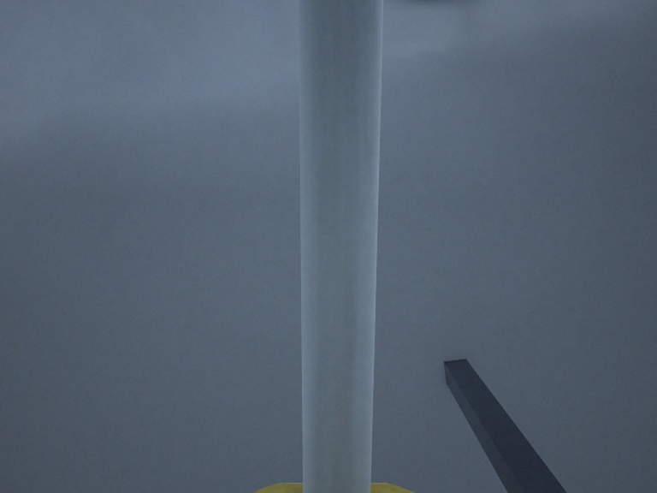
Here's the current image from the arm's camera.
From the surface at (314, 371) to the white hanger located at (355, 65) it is 25mm.
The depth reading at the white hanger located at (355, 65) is 52mm.
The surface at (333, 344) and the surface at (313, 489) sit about 15mm from each other.
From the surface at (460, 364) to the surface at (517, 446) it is 415mm.
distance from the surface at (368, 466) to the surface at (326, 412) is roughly 9mm
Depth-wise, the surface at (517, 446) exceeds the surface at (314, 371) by 852mm.
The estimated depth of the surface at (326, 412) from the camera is 61mm.
